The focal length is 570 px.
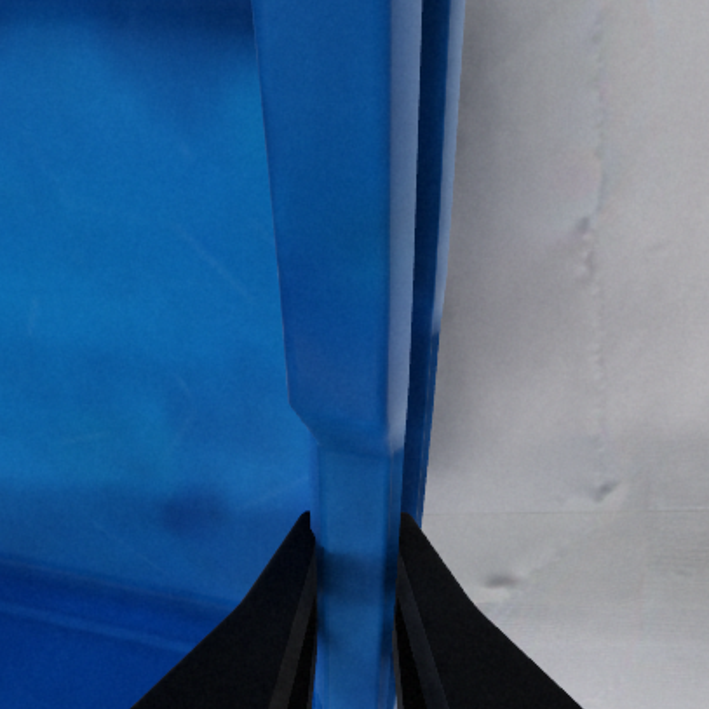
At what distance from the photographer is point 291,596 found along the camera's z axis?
0.074 metres

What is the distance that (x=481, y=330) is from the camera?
7.08 inches

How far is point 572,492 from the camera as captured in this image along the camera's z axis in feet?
0.654

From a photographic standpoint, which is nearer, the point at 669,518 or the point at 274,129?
the point at 274,129

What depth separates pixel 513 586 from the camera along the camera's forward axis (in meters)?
0.226

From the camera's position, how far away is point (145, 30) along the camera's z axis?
0.123 meters

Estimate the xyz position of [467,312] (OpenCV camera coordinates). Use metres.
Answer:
(0.035, -0.012, 0.178)

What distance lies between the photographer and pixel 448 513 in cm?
21.6

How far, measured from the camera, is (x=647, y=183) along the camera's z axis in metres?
0.151

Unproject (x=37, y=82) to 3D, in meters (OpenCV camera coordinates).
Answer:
(-0.072, -0.062, 0.134)

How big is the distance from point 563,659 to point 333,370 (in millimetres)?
237

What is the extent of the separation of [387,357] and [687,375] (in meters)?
0.147

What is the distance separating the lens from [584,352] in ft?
0.576

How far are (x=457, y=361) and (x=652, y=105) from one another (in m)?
0.087

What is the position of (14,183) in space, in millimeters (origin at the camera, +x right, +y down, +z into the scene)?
(-85, -43, 147)

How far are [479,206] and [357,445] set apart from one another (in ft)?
0.359

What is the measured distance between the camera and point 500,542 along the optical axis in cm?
21.7

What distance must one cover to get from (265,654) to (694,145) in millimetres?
152

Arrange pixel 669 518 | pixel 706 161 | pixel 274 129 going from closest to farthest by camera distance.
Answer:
pixel 274 129
pixel 706 161
pixel 669 518

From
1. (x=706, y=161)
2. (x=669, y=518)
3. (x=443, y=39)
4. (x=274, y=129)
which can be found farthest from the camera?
(x=669, y=518)

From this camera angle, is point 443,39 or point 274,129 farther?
point 443,39

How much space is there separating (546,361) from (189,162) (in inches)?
4.65
